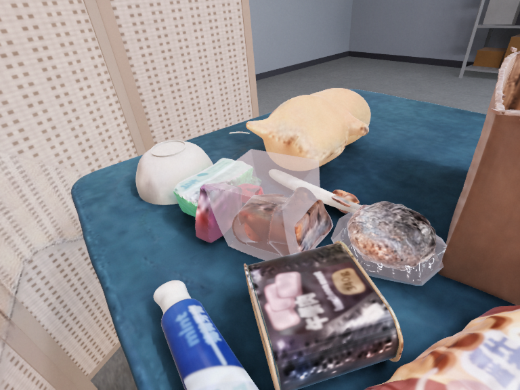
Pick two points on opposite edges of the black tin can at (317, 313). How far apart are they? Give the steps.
True span ≈ 8.8 cm
Endpoints: (258, 329), (383, 296)
Apparent span = √((383 − 258)² + (329 − 296)²) = 129 px
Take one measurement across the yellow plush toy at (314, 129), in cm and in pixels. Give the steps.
True span ≈ 10.1 cm
Endpoints: (296, 96), (331, 160)
Apparent span = √((331 − 296)² + (160 − 96)²) = 73 px
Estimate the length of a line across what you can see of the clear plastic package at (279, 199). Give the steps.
True span ≈ 11.1 cm
Endpoints: (214, 216), (320, 189)
Apparent span = √((320 − 214)² + (216 − 189)²) = 109 px
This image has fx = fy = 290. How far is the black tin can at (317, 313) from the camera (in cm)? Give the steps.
Distance = focal length × true span / apparent span = 290 × 8.8 / 129 = 19.8 cm
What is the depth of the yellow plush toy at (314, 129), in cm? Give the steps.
Distance = focal length × true span / apparent span = 290 × 10.1 / 73 = 40.1 cm
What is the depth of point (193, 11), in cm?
87.1
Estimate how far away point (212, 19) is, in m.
0.92
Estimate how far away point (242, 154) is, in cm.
51.4
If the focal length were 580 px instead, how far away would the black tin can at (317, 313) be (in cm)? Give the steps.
Distance = focal length × true span / apparent span = 580 × 8.8 / 129 = 39.6 cm
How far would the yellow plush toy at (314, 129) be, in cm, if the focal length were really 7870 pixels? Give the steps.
Distance = focal length × true span / apparent span = 7870 × 10.1 / 73 = 1088.9 cm
